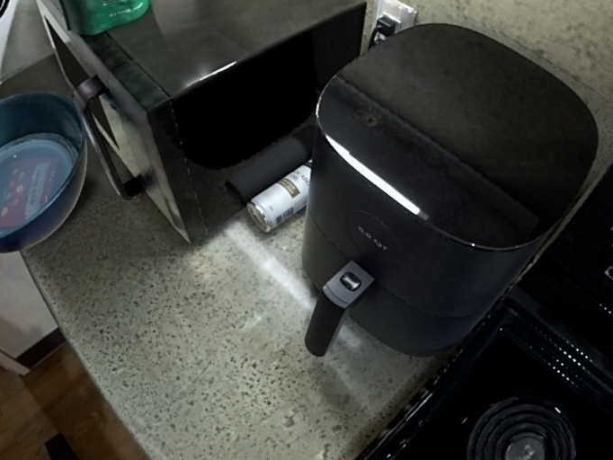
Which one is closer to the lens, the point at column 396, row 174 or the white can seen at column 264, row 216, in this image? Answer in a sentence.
Between the point at column 396, row 174 and the white can seen at column 264, row 216, the lens is nearest to the point at column 396, row 174.
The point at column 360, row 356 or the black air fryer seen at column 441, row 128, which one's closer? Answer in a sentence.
Comparing the black air fryer seen at column 441, row 128 with the point at column 360, row 356, the nearer to the camera is the black air fryer seen at column 441, row 128.
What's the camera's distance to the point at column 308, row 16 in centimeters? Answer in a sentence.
In camera coordinates, the point at column 308, row 16 has a depth of 50.2 centimeters.
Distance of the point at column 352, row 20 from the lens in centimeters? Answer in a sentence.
The camera sees the point at column 352, row 20 at a depth of 53.7 centimeters.
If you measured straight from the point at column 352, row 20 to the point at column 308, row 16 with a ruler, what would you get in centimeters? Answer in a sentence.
In the real scene, the point at column 352, row 20 and the point at column 308, row 16 are separated by 6.8 centimeters, point to point.
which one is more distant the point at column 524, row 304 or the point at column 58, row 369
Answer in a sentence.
For the point at column 524, row 304 versus the point at column 58, row 369, the deeper object is the point at column 58, row 369.
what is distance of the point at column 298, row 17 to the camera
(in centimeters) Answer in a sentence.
Measured from the camera, the point at column 298, row 17 is 50.1 centimeters away.
